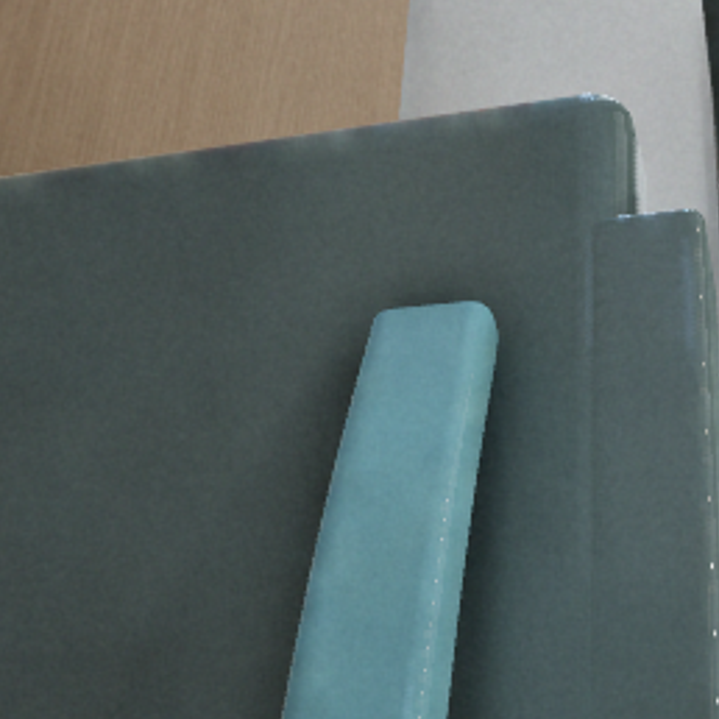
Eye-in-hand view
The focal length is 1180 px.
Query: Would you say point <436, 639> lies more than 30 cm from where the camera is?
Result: No.
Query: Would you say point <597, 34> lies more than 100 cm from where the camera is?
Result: No.
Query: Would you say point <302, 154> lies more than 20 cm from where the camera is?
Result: Yes.
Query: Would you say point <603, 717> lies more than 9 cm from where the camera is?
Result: Yes.
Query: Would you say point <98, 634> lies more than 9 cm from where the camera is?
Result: Yes.
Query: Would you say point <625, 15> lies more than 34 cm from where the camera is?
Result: Yes.
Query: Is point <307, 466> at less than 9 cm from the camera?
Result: No.
